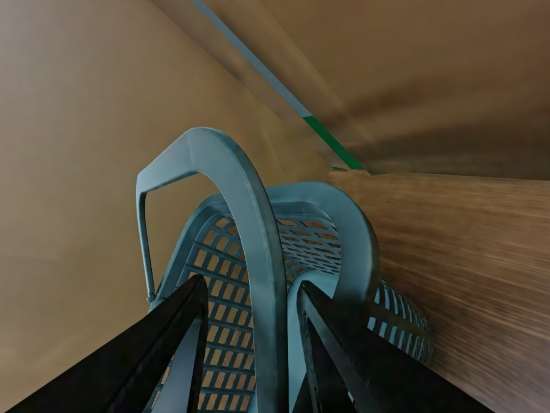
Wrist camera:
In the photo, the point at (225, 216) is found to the left of the gripper.
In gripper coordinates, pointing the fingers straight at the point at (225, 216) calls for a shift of 37 mm left and 79 mm down.
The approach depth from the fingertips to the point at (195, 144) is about 50 mm.
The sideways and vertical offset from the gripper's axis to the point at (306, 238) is 60 mm right and 65 mm down.
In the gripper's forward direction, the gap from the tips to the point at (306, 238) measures 142 mm.
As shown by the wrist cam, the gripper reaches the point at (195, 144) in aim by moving up.
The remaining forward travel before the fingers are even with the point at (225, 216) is 223 mm.
